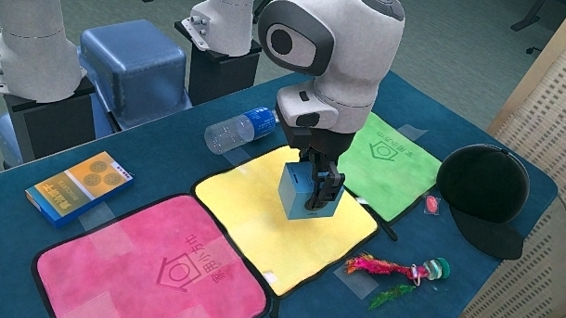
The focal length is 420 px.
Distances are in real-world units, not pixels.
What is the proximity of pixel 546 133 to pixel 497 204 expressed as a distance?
41.2 cm

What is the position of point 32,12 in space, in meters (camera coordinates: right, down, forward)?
(-0.454, -0.266, 0.768)

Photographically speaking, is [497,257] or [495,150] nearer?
[497,257]

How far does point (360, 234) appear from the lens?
0.82m

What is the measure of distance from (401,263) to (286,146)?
0.35 metres

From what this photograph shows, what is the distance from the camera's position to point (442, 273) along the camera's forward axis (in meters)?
0.78

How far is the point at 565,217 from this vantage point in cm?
117.2

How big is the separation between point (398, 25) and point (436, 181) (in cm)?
57.0

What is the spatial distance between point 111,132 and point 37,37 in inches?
13.48

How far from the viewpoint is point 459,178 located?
909 millimetres

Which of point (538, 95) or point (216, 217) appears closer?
point (216, 217)

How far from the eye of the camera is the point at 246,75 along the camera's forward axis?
126.4 cm

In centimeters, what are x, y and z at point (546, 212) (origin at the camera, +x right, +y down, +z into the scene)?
(75.9, 15.5, 120.8)

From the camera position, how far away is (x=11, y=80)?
848mm

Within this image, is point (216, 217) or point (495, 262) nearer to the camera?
point (216, 217)

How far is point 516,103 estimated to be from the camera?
46.71 inches

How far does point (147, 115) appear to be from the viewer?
1.14 m
